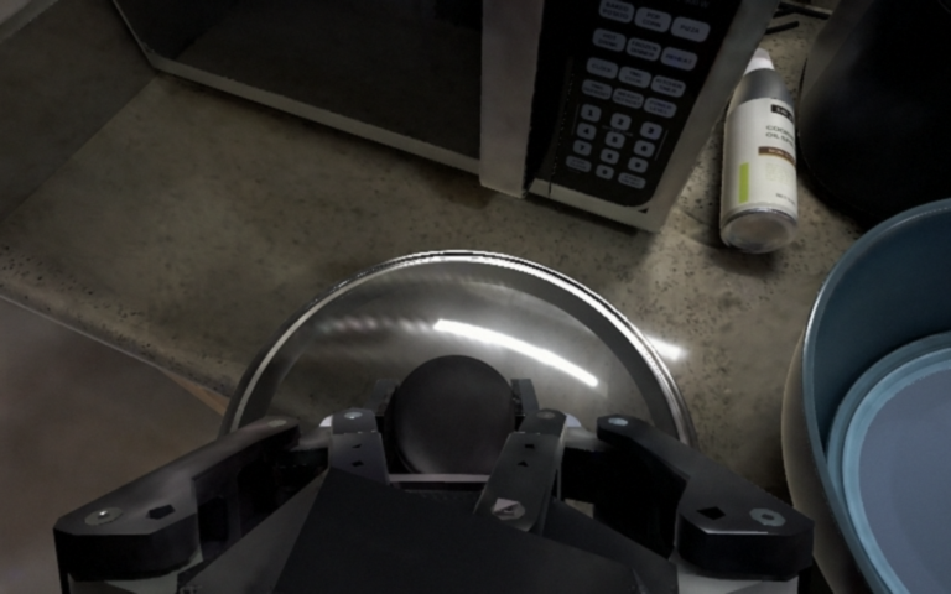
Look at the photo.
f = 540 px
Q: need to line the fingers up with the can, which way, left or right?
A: right
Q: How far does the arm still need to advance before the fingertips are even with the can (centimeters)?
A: approx. 24.2 cm
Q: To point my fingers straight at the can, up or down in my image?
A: up
